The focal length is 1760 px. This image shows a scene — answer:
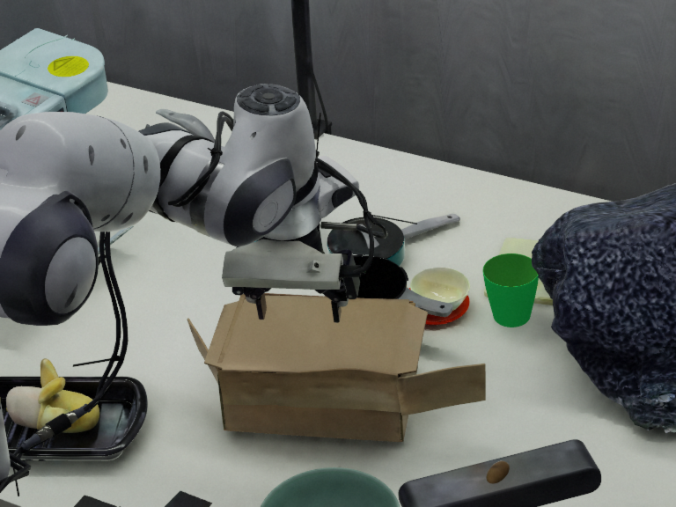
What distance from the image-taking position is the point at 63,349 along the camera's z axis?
2453mm

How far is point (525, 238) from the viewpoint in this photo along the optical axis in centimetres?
258.7

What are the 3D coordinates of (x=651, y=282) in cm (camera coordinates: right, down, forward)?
(40.0, 3.6, 224.2)

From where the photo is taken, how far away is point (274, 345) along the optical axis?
7.354ft

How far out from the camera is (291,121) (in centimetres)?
187.4

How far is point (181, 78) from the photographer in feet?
10.844

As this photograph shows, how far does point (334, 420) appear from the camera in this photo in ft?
7.336

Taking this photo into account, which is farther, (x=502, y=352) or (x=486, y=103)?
(x=486, y=103)

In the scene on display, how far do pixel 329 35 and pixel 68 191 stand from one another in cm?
157.4

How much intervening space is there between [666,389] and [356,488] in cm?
41.0

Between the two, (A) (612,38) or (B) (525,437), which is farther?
(A) (612,38)

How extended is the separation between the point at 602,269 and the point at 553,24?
71.4cm

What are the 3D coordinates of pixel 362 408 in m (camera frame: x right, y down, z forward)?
(0.031, 0.196, 2.215)

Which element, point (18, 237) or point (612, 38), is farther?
point (612, 38)

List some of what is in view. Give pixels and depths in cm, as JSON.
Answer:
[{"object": "small teal pan", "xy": [443, 219], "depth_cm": 261.6}, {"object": "brown box", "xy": [356, 394], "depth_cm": 220.0}, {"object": "green cup", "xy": [515, 303], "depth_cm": 238.3}]

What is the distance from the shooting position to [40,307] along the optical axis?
4.897 ft

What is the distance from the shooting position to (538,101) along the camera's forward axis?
2.932 metres

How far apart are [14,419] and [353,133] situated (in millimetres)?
1073
